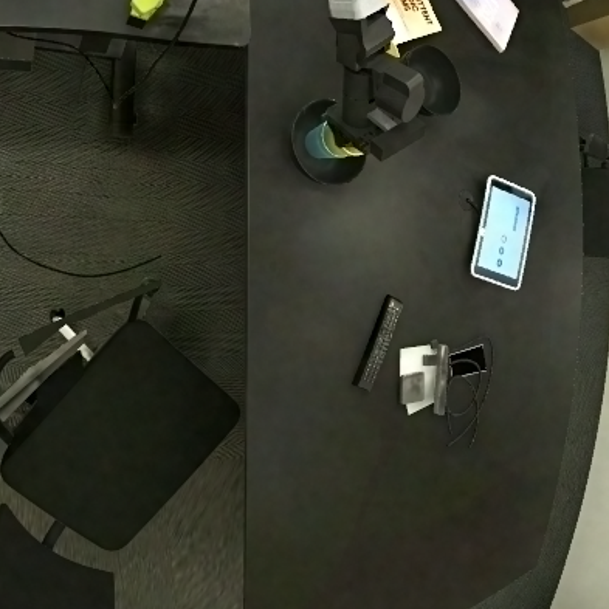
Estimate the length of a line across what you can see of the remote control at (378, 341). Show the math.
Actual span ≈ 21.2 cm
Edge pixels: (360, 388), (396, 297)
Span in the image = √((396 − 360)² + (388 − 297)²) = 98 px
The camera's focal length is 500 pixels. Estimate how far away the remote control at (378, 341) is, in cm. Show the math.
Depth = focal length × actual span ÷ span in the image = 500 × 21.2 ÷ 98 = 108.2 cm
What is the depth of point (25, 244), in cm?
142.7
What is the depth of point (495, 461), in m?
1.247
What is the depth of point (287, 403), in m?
0.964
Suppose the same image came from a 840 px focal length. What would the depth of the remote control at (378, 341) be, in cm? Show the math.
Depth = focal length × actual span ÷ span in the image = 840 × 21.2 ÷ 98 = 181.7 cm
